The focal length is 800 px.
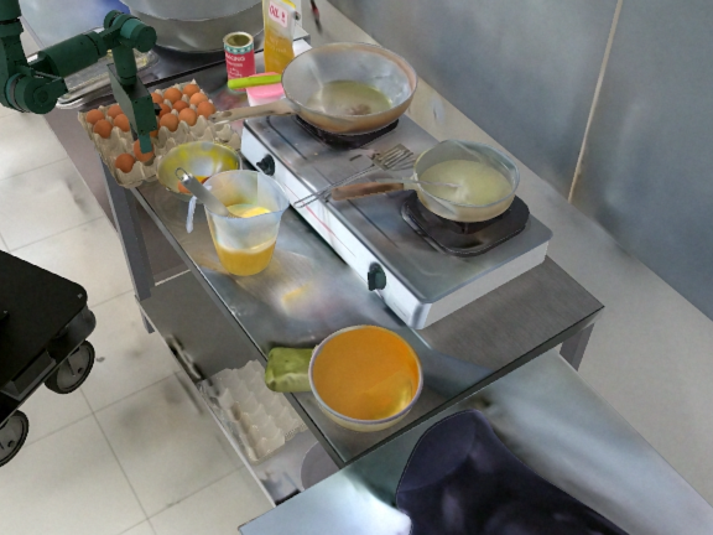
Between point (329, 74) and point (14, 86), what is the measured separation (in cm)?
75.4

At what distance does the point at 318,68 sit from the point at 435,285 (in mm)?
688

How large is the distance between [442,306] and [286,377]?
1.054ft

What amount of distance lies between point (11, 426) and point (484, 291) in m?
1.434

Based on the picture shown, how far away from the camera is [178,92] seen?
201.5cm

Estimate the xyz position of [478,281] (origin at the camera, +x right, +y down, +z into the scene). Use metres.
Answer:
(0.237, 0.028, 1.540)

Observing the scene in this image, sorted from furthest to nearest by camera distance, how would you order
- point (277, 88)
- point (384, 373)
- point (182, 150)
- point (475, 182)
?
point (277, 88), point (182, 150), point (475, 182), point (384, 373)

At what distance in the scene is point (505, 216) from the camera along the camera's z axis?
1.626 meters

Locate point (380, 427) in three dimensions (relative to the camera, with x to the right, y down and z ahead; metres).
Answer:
(0.042, 0.275, 1.368)

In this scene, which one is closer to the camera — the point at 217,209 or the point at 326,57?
the point at 217,209

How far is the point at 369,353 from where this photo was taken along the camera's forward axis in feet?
4.916

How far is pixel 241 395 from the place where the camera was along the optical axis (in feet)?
7.374

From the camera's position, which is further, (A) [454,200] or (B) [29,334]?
(B) [29,334]

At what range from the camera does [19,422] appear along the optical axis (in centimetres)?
228.2

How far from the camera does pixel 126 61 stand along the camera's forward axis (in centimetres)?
165.6

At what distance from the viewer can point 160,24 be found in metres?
2.130

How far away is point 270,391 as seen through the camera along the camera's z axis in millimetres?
2231
